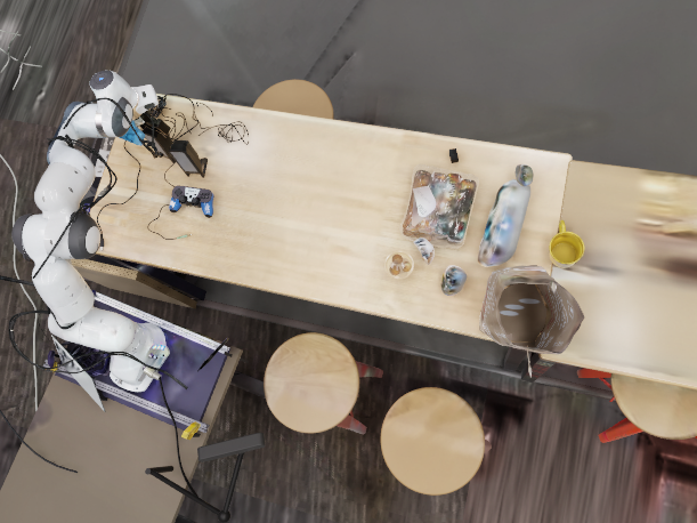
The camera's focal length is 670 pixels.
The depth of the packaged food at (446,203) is 1.94 meters.
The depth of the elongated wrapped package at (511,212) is 1.92 meters.
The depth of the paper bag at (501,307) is 1.93 meters.
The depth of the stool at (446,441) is 2.19 meters.
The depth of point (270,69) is 3.40 meters.
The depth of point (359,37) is 3.36 meters.
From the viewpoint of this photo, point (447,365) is 2.88 meters away.
